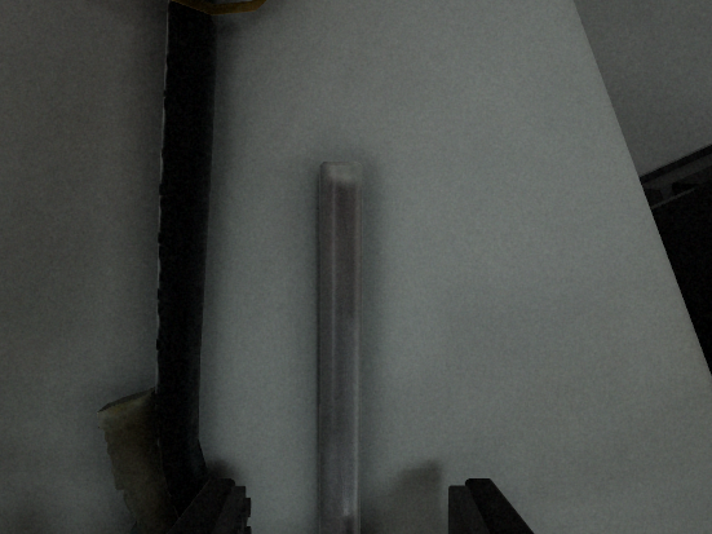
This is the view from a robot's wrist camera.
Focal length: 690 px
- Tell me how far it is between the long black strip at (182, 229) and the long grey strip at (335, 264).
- Around 2.9 centimetres.
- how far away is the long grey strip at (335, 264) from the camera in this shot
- Around 13.1 centimetres.
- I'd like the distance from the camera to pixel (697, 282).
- Around 52.1 centimetres.
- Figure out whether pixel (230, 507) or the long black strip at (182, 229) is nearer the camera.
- Pixel (230, 507).
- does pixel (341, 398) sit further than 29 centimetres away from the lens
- Nope.
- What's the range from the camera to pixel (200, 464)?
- Around 14.1 centimetres.
